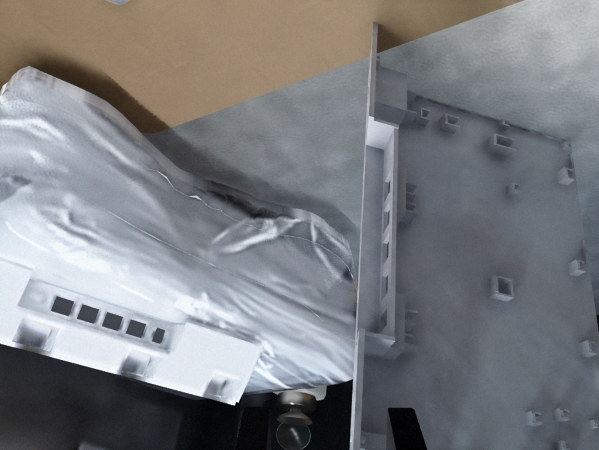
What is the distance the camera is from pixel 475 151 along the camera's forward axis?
35.0cm

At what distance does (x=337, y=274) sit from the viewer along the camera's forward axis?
47.3 centimetres

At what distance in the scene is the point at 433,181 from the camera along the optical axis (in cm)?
33.1

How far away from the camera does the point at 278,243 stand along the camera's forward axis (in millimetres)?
440

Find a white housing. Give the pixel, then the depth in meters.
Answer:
(154, 344), 0.408 meters

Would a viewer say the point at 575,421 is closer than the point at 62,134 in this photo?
Yes

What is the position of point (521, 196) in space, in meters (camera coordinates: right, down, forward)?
(0.122, -0.016, 0.346)

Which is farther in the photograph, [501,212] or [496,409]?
[501,212]

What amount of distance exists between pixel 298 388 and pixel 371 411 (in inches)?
12.90

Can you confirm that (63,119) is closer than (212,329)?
Yes

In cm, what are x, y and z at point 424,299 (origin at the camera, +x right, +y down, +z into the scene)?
(5.9, 3.5, 29.6)

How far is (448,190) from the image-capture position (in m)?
0.33

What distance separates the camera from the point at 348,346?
1.673 ft

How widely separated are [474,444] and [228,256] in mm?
207

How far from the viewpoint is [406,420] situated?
0.17m

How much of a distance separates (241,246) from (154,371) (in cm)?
9.8

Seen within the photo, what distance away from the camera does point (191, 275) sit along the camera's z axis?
15.86 inches

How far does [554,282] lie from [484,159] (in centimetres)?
7.6
